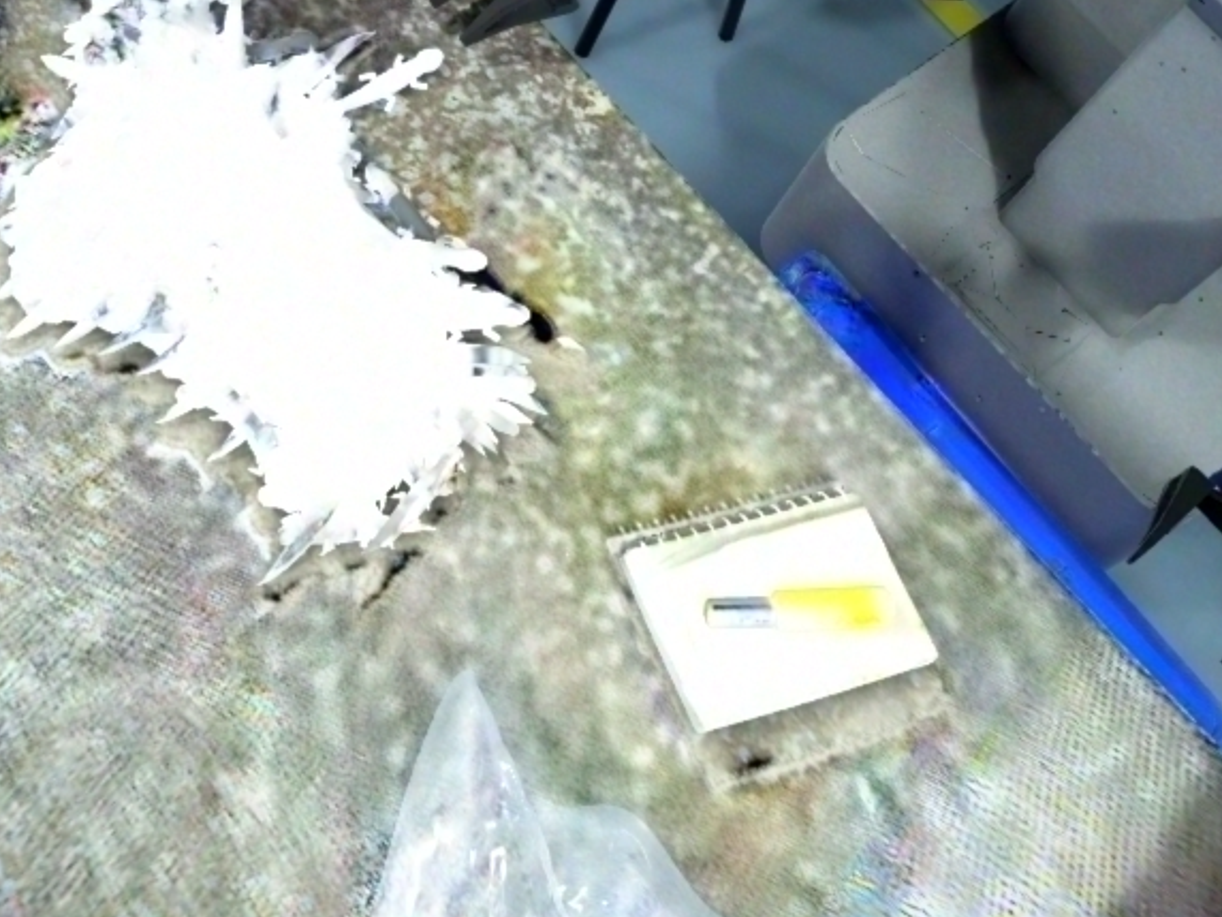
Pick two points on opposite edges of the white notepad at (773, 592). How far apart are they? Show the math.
Physical span ≈ 10.5 cm
Edges: (751, 519), (807, 700)
Span in pixels = √((807 − 751)² + (700 − 519)²) = 189 px
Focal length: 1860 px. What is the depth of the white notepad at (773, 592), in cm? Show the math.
Depth = focal length × physical span / span in pixels = 1860 × 10.5 / 189 = 103.3 cm
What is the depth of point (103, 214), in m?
1.049
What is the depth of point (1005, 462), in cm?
181.0
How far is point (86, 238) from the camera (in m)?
1.042
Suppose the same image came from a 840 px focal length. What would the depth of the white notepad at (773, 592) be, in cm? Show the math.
Depth = focal length × physical span / span in pixels = 840 × 10.5 / 189 = 46.7 cm
